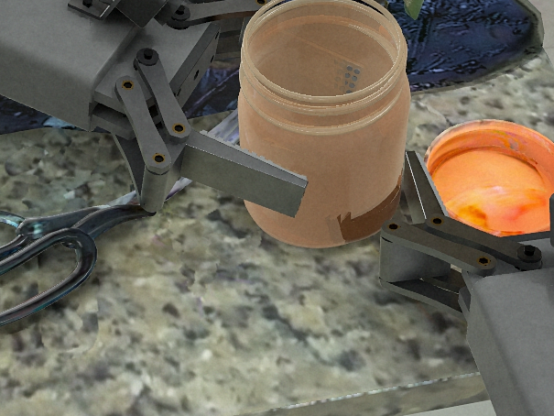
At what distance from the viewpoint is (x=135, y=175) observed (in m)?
0.48

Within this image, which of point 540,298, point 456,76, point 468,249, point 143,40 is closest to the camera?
point 540,298

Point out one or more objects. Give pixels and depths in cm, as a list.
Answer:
- black handled scissors (44, 229): 50.6 cm

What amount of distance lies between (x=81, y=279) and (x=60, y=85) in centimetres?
9.1

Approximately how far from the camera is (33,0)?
0.48 meters

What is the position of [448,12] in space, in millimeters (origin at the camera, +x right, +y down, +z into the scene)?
(104, -119, 629)

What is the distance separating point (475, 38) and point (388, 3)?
5.7 centimetres

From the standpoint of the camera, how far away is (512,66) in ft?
1.95

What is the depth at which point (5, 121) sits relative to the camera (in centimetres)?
56.5

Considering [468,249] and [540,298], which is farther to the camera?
[468,249]

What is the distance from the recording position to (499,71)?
1.941 feet

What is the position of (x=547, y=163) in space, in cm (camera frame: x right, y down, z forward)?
(14.2, -2.3, 54.0)

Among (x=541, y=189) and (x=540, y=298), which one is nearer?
(x=540, y=298)

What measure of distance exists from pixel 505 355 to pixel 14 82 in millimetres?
256

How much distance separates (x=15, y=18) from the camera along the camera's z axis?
47.3 cm

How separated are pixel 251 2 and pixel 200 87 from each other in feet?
0.27

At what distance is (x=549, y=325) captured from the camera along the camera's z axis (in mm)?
400

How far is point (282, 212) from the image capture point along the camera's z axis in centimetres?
47.8
